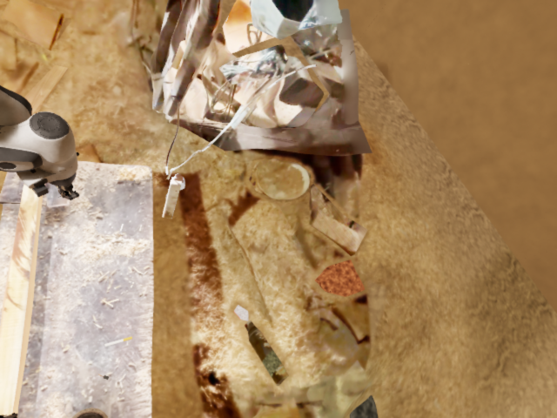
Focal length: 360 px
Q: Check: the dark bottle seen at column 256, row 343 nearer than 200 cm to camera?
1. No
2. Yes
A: 2. Yes
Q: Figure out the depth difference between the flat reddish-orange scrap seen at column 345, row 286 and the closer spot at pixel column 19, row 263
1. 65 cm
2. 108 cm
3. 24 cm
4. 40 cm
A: 4. 40 cm
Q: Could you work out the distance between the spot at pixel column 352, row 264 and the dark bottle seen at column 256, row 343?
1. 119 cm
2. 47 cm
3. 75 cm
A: 2. 47 cm
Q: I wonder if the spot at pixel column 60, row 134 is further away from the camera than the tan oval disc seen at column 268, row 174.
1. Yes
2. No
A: 2. No
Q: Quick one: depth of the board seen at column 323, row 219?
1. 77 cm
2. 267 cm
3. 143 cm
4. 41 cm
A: 3. 143 cm
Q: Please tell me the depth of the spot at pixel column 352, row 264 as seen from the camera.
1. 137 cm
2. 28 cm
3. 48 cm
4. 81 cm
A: 1. 137 cm
